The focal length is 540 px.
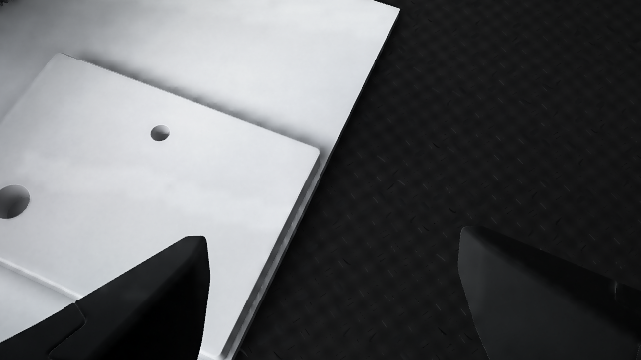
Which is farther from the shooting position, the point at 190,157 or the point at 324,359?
the point at 190,157

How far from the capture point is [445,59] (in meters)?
0.31

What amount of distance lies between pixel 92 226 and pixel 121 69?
98 mm

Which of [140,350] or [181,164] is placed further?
[181,164]

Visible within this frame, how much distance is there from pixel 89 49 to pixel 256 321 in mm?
179

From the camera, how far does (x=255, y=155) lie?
255 mm

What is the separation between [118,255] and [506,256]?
18.6 cm

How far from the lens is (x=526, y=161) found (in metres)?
0.28

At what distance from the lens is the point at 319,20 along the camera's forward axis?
1.019ft

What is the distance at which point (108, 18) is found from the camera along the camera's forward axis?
0.31 m

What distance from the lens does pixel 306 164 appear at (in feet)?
0.83

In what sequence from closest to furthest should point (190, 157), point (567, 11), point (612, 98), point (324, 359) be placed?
point (324, 359)
point (190, 157)
point (612, 98)
point (567, 11)

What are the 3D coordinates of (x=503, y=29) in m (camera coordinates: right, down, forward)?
(0.107, -0.088, 0.318)

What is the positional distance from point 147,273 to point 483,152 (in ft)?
0.74

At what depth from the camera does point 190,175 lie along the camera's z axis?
0.819 feet

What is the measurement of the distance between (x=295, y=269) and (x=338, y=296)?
2.4cm

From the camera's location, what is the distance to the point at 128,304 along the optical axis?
0.07 m

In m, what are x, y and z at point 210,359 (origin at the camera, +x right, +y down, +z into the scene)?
(-0.046, 0.076, 0.225)

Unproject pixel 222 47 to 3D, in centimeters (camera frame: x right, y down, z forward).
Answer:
(-5.4, -7.4, 30.1)

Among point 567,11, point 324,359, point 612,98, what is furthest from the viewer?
point 567,11

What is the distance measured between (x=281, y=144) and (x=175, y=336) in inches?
6.98

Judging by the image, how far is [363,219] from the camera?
26.3 centimetres

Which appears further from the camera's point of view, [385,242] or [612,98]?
[612,98]
